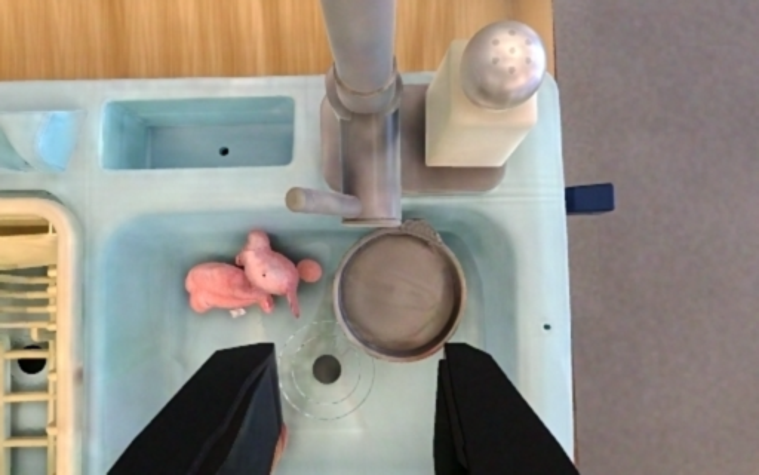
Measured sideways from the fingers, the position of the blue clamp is 13.9 cm right.
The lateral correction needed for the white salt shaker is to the right.
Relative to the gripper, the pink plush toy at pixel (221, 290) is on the left.
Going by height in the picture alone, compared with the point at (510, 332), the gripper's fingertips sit lower.
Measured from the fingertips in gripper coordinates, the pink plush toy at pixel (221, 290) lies 8.6 cm left, 5.0 cm down and 14.1 cm forward.
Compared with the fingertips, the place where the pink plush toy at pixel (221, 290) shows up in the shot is higher.
